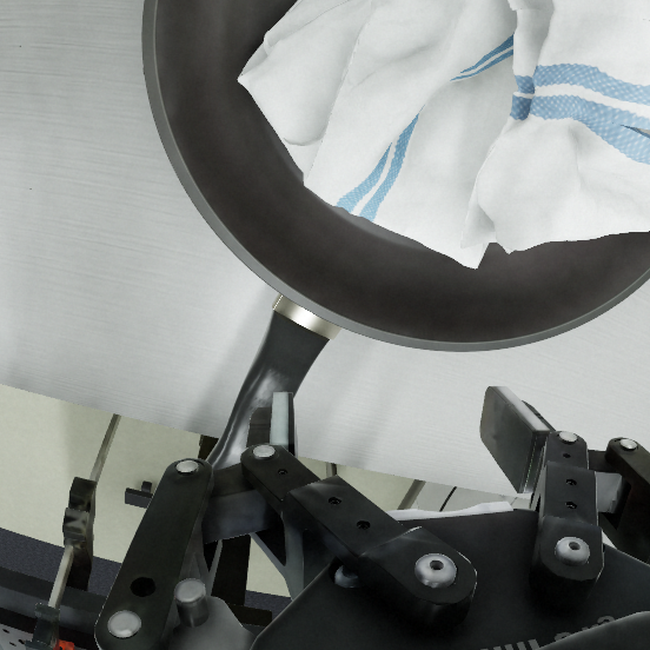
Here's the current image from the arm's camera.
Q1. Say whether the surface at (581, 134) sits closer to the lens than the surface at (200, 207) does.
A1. Yes

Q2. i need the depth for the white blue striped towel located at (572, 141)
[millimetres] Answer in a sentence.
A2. The white blue striped towel located at (572, 141) sits 175 mm from the camera.

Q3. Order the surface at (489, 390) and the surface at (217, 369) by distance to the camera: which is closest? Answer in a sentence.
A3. Measured from the camera, the closer of the surface at (489, 390) and the surface at (217, 369) is the surface at (489, 390).

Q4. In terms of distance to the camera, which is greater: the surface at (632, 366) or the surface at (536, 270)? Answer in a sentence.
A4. From the camera's viewpoint, the farther of the surface at (632, 366) and the surface at (536, 270) is the surface at (632, 366).

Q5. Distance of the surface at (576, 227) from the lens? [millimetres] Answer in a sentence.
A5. From the lens, the surface at (576, 227) is about 205 mm away.

